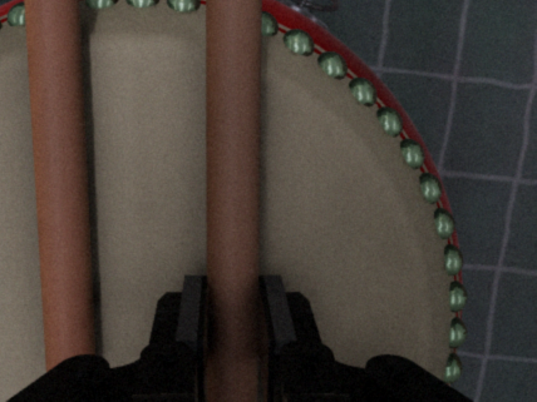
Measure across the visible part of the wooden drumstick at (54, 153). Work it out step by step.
True span ≈ 1.5 cm
Opposite edges: (33, 154), (86, 152)
Span in the image = √((86 − 33)² + (154 − 152)²) = 53 px
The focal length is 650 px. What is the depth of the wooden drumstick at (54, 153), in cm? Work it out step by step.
Distance from the camera = focal length × true span ÷ span in the image = 650 × 1.5 ÷ 53 = 18.4 cm
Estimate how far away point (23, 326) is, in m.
0.207
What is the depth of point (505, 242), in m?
0.340
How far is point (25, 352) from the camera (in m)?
0.208
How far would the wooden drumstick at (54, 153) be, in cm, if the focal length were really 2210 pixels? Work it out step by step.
Distance from the camera = focal length × true span ÷ span in the image = 2210 × 1.5 ÷ 53 = 62.5 cm
